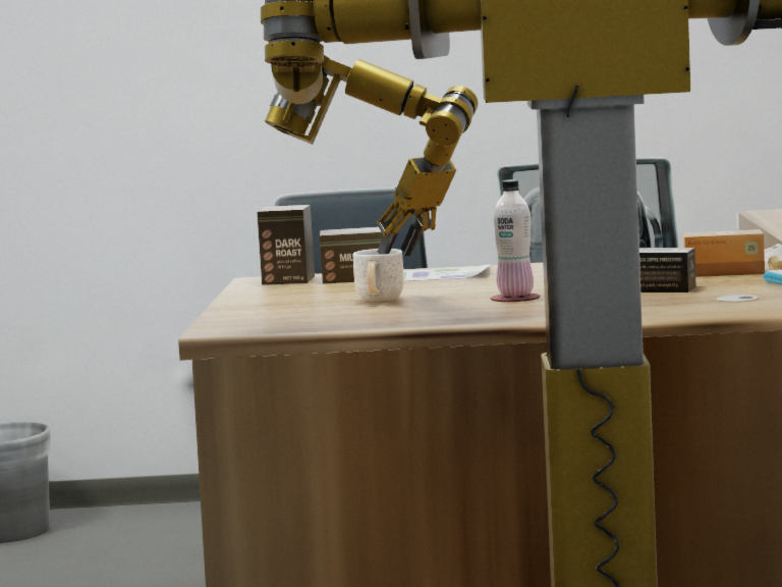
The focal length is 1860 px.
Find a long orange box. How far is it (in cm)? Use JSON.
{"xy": [738, 250], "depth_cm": 355.3}
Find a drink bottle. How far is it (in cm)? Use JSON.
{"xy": [511, 238], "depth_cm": 338.3}
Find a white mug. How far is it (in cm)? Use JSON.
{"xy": [382, 280], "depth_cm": 344.8}
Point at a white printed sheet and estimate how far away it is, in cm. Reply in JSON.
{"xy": [454, 272], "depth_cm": 381.2}
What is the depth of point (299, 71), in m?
3.018
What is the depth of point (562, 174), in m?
2.808
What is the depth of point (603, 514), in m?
2.873
